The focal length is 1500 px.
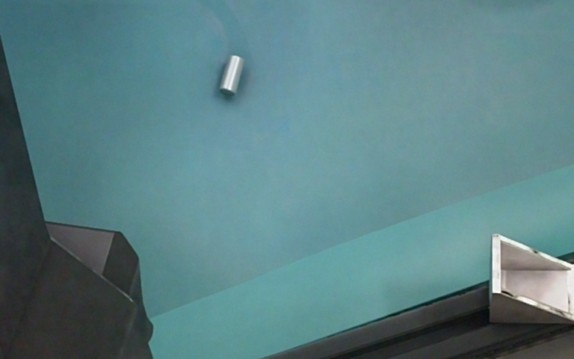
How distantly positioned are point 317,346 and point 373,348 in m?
0.02

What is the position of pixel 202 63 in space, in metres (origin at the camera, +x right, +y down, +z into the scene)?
(-0.030, -0.042, 0.542)

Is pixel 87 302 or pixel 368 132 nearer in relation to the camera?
pixel 87 302

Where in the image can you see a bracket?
[537, 274]

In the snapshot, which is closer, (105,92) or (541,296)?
(541,296)

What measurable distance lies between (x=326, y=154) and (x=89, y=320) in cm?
20.0

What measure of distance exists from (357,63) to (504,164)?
0.06 meters

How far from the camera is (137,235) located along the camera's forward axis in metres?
0.52

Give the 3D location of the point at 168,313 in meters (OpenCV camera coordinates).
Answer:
(-0.040, 0.045, 0.509)

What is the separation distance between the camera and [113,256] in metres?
0.35

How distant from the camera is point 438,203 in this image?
0.51m

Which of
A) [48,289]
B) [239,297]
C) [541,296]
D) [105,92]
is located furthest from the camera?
[105,92]

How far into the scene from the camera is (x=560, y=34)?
1.745ft

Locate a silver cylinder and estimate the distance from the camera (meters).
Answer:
(232,75), 0.532 meters

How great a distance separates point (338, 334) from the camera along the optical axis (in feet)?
1.57

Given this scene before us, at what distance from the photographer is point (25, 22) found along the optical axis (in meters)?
0.56

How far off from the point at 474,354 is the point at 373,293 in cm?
4.3

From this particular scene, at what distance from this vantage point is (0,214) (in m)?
0.30

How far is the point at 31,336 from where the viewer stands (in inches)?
12.60
